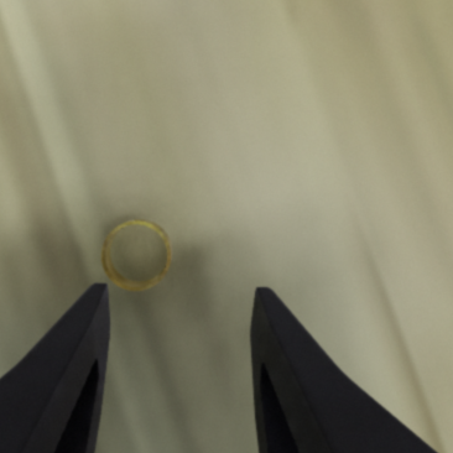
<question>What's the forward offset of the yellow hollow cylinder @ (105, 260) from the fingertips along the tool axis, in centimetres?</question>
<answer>3.0</answer>
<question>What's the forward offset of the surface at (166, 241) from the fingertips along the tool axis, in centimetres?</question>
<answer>3.1</answer>
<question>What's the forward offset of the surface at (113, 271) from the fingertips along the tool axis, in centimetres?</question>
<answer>3.1</answer>
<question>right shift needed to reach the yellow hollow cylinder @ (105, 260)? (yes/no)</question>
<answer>no</answer>
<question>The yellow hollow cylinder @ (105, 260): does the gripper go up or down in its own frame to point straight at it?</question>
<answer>down</answer>
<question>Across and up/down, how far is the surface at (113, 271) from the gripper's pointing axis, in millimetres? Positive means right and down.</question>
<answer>-20, 17</answer>
